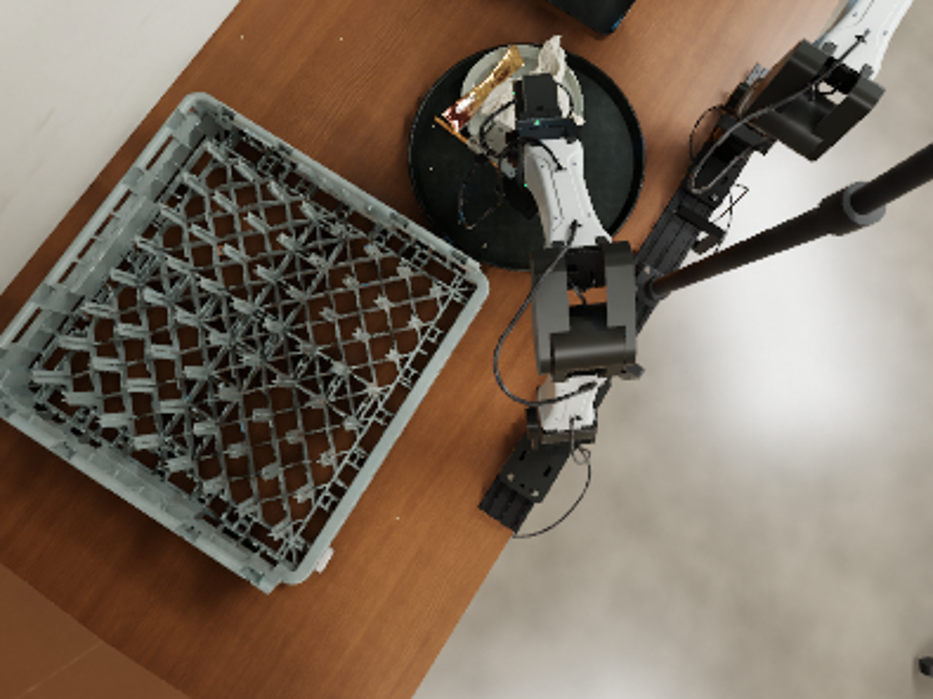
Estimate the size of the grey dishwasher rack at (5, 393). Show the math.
Actual span ~ 49.9 cm
Opposite edges: (127, 501), (339, 175)
Span in pixels = sqrt((339 - 127)**2 + (501 - 175)**2) = 389 px
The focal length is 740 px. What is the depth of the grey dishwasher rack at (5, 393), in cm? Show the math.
Distance from the camera = focal length * actual span / span in pixels = 740 * 49.9 / 389 = 94.9 cm
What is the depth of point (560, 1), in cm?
118.9
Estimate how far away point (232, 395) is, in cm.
100.7
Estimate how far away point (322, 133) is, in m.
1.130
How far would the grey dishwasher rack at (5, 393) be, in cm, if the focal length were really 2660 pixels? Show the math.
Distance from the camera = focal length * actual span / span in pixels = 2660 * 49.9 / 389 = 341.2 cm
